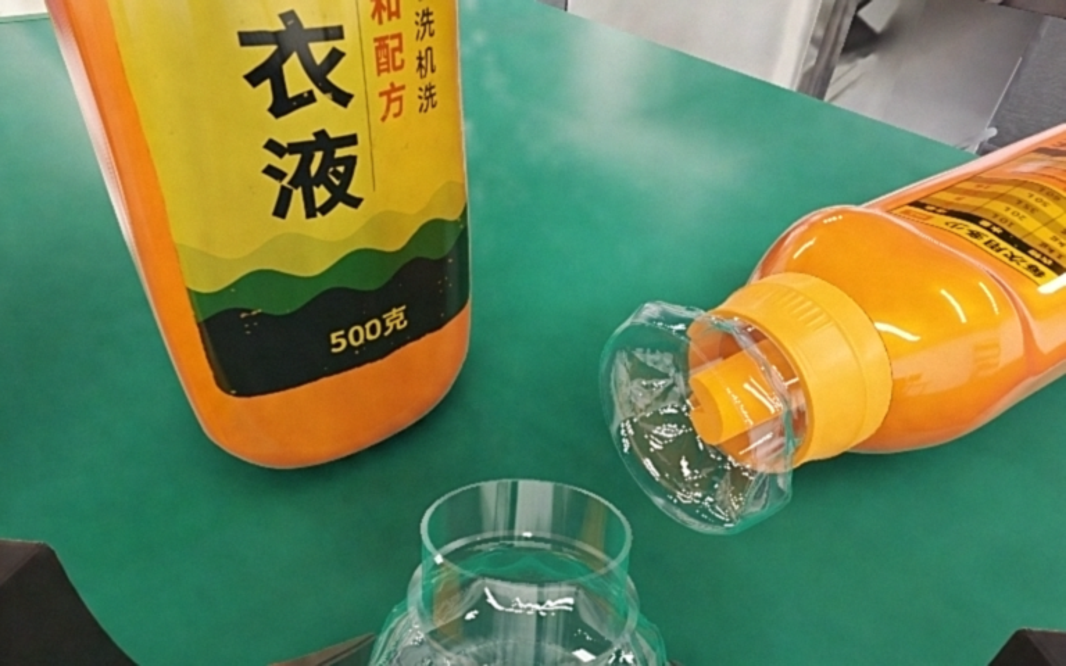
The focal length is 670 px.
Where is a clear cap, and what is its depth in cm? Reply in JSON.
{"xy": [662, 387], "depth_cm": 17.7}
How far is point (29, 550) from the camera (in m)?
0.049
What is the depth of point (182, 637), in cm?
16.3
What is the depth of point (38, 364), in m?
0.236
